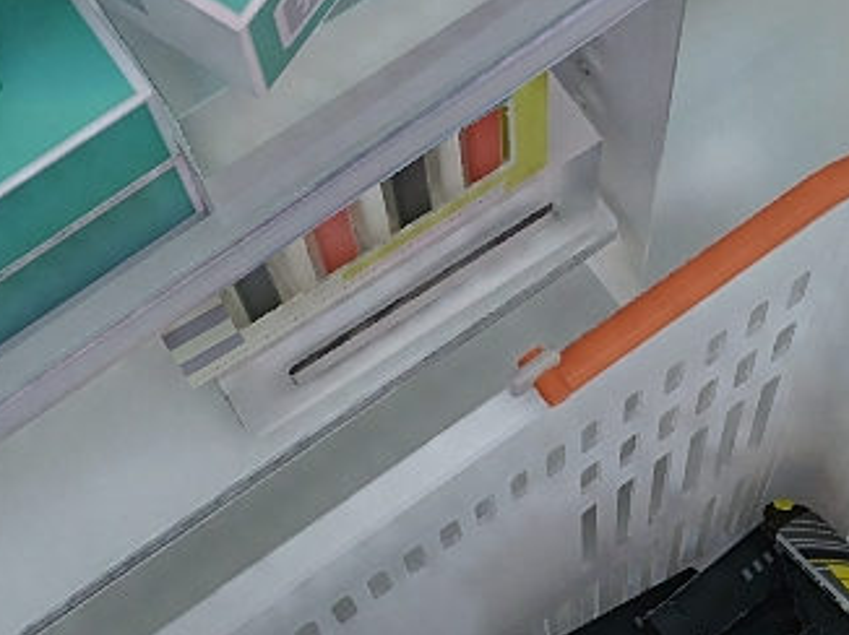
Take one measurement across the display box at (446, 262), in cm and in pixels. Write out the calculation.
Real span ≈ 14.2 cm
Edges: (252, 440), (593, 129)
Span in the image = √((593 - 252)² + (440 - 129)²) = 462 px
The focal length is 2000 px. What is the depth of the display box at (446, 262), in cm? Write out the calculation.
Depth = focal length × real span / span in the image = 2000 × 14.2 / 462 = 61.5 cm
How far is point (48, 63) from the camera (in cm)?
37.1
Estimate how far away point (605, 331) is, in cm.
58.5
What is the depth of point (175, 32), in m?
0.358
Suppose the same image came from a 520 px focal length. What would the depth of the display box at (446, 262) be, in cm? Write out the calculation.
Depth = focal length × real span / span in the image = 520 × 14.2 / 462 = 16.0 cm
